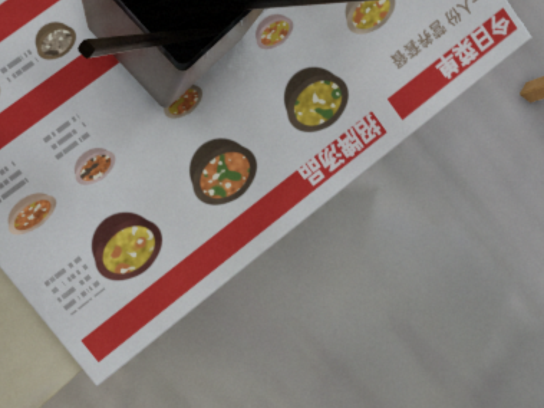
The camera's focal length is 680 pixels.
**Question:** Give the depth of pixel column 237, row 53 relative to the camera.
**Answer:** ~500mm

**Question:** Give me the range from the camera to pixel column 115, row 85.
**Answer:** ~479mm

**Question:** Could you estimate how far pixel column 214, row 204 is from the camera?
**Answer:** ~491mm

